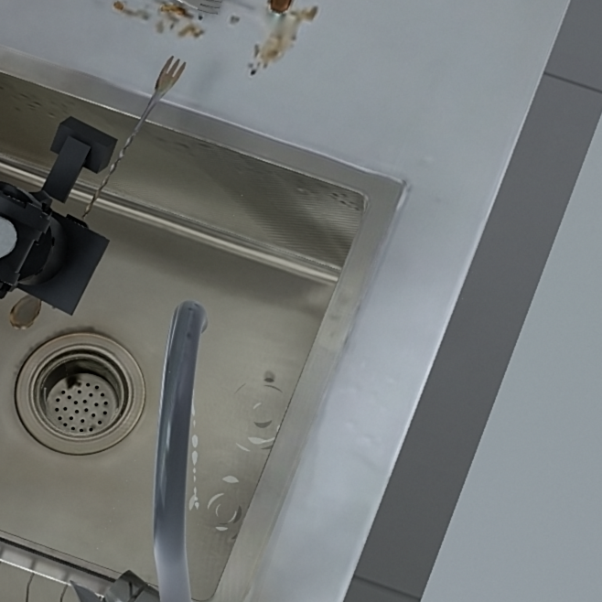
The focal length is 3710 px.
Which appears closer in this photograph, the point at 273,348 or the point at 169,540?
the point at 169,540

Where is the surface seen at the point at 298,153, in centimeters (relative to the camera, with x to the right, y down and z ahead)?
(-0.2, -12.1, 304.3)

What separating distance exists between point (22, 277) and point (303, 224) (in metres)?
0.407

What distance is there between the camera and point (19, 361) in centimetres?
315.2

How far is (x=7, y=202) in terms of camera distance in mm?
2704

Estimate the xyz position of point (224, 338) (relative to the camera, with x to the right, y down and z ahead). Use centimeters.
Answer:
(-6.5, 3.2, 316.1)

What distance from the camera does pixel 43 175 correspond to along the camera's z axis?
3.216 meters

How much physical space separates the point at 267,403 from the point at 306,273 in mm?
124

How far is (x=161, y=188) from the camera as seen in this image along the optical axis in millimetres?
3170

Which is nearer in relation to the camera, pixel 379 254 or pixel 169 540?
pixel 169 540

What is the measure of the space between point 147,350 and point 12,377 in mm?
117

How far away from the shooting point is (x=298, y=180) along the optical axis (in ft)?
10.012

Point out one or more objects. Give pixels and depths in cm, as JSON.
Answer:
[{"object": "twisted spoon fork utensil", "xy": [161, 90], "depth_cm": 299.8}, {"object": "wire sink rack", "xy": [89, 571], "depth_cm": 289.9}, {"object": "sink drain strainer", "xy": [57, 379], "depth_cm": 317.7}]

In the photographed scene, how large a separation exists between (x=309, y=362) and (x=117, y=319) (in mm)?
256

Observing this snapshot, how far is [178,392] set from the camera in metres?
2.580

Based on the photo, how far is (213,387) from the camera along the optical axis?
3.144 metres

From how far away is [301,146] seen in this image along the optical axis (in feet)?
9.992
